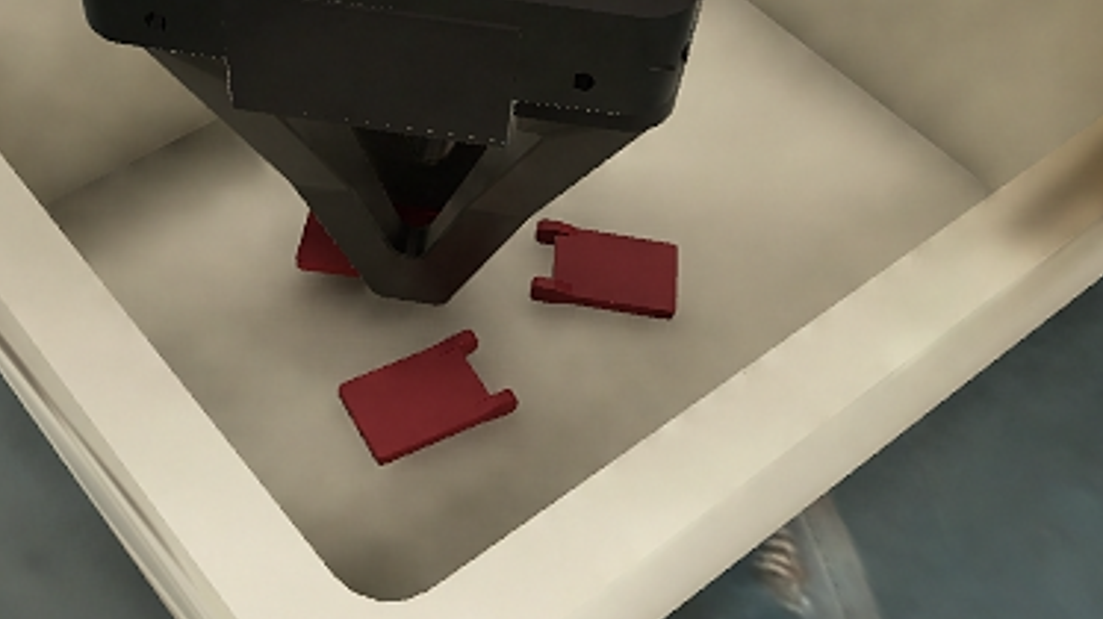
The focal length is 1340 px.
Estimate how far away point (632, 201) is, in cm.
26.5
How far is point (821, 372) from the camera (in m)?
0.177
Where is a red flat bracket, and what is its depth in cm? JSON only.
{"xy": [597, 254], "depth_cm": 25.3}
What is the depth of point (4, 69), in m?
0.232
